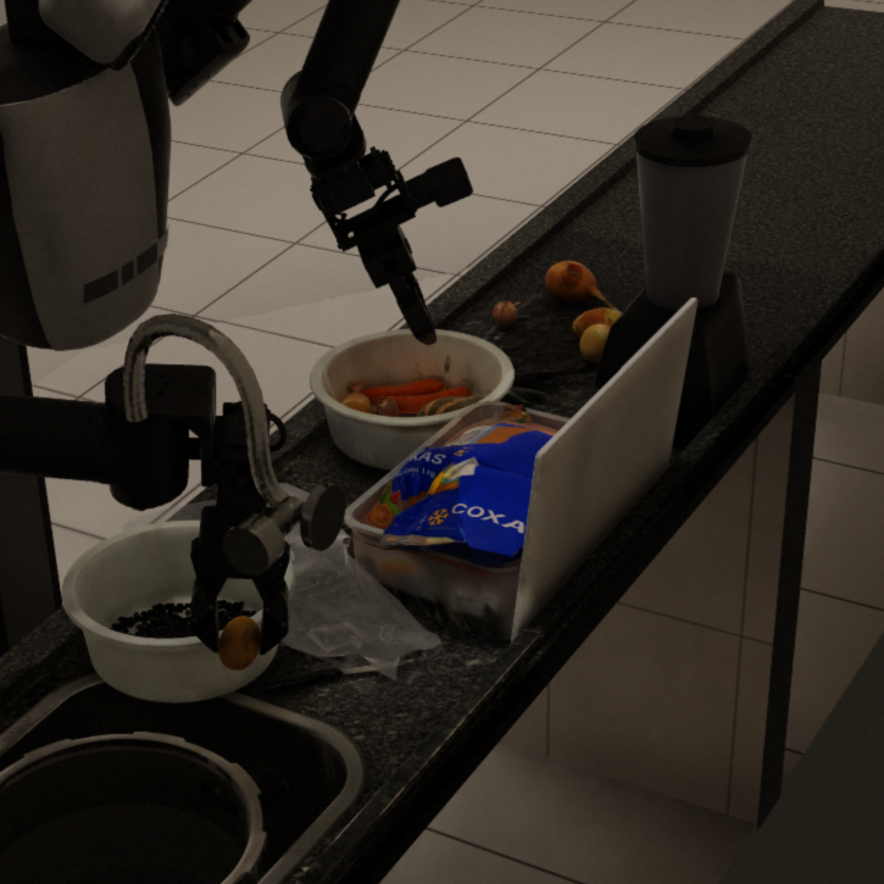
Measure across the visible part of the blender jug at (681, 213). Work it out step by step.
Actual size ~ 11.1 cm
Edges: (641, 213), (735, 213)
Size in pixels = 735 - 641 = 94 px
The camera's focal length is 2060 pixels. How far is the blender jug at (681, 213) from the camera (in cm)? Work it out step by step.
Distance from the camera = focal length * actual size / size in pixels = 2060 * 11.1 / 94 = 243.3 cm
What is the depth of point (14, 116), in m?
2.16
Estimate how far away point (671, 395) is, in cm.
236.2
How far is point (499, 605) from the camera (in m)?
2.22
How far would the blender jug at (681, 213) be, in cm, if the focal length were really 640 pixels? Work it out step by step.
Distance from the camera = focal length * actual size / size in pixels = 640 * 11.1 / 94 = 75.6 cm
